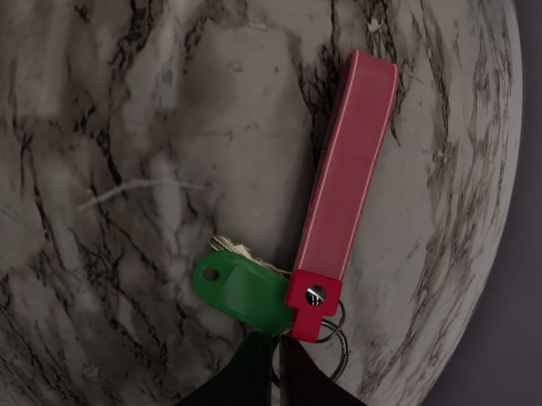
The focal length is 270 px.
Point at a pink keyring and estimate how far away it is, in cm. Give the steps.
Pixel: (334, 233)
Edges: (309, 201), (361, 214)
Size in pixels = sqrt((361 - 309)^2 + (214 - 201)^2) = 54 px
Actual size ≈ 1.8 cm
Depth = focal length * actual size / size in pixels = 270 * 1.8 / 54 = 9.0 cm
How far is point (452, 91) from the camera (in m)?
0.134
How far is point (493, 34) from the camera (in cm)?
15.5
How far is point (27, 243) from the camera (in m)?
0.061
